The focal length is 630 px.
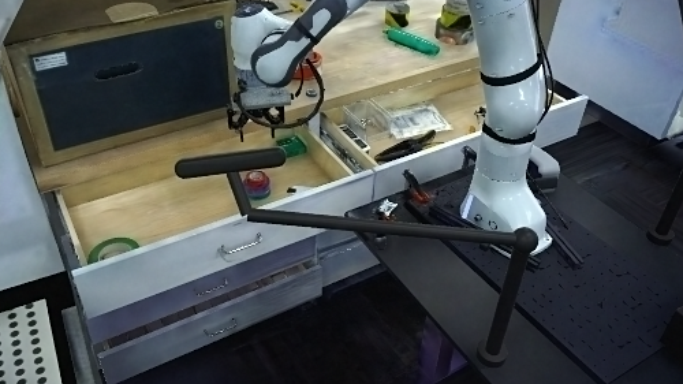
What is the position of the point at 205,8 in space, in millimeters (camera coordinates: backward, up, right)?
(-1505, 444, -330)

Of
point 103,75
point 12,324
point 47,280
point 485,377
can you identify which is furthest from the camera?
point 103,75

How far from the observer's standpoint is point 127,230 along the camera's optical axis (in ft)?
5.139

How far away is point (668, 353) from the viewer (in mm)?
1256

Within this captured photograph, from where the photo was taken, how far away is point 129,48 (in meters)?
1.454

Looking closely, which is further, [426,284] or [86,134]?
[86,134]

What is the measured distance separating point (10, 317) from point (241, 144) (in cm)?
77.2

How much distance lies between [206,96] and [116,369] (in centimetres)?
89.6

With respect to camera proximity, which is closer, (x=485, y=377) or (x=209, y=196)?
(x=485, y=377)

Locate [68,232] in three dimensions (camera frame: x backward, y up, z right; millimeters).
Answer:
(-1479, -98, -653)

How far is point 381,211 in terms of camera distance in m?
1.545

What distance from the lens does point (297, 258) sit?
6.977 feet

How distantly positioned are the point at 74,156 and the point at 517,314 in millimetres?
1097

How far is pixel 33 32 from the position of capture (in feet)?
4.404

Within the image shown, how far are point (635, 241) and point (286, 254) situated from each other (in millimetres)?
1049

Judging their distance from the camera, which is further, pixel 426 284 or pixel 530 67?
pixel 426 284

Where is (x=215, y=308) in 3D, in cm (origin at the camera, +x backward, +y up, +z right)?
(-199.2, -37.0, -40.3)

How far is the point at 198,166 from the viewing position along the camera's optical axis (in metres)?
0.959

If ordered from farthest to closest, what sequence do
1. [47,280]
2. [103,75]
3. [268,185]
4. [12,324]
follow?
[268,185], [103,75], [47,280], [12,324]

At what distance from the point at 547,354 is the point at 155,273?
851 millimetres

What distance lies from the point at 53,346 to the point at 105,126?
55.5 cm

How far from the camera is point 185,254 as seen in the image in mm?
1436

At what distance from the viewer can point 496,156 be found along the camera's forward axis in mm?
1367
